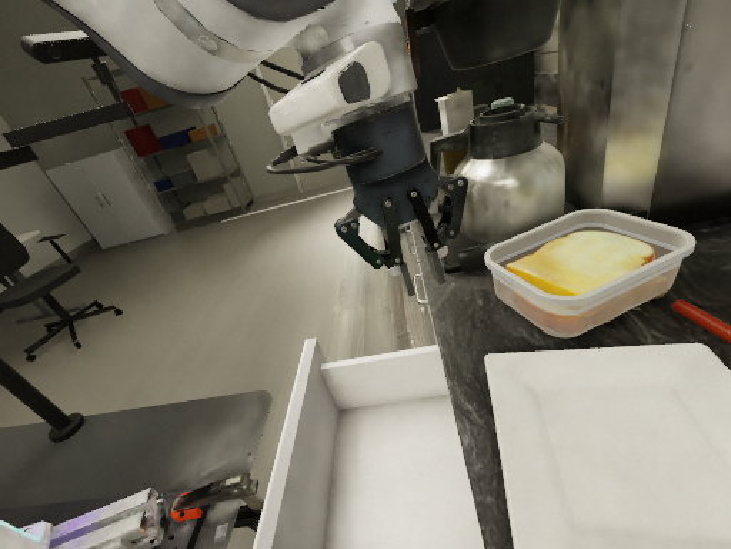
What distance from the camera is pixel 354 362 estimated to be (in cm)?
51.0

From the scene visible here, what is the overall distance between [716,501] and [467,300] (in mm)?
268

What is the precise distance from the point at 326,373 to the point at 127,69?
16.72 inches

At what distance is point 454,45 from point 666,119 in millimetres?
256

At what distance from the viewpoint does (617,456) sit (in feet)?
0.791

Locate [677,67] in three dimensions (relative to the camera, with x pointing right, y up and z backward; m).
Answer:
(0.329, 0.218, -0.354)

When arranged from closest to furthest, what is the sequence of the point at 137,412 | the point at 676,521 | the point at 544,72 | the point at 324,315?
the point at 676,521
the point at 137,412
the point at 544,72
the point at 324,315

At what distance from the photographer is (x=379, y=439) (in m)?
0.502

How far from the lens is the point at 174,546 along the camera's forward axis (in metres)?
0.379

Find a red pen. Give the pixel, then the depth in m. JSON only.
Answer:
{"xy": [680, 308], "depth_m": 0.334}

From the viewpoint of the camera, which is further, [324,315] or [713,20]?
[324,315]

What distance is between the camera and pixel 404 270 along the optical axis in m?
0.340

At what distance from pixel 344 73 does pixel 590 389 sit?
0.317 metres

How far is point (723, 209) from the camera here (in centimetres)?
43.2

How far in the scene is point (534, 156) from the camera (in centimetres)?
45.8

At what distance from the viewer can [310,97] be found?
0.219 meters

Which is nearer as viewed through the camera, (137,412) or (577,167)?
(577,167)

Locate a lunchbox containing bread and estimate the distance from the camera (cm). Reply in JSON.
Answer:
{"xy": [588, 309], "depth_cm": 32.1}

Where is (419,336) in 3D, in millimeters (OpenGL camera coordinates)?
(263, -305, -1644)
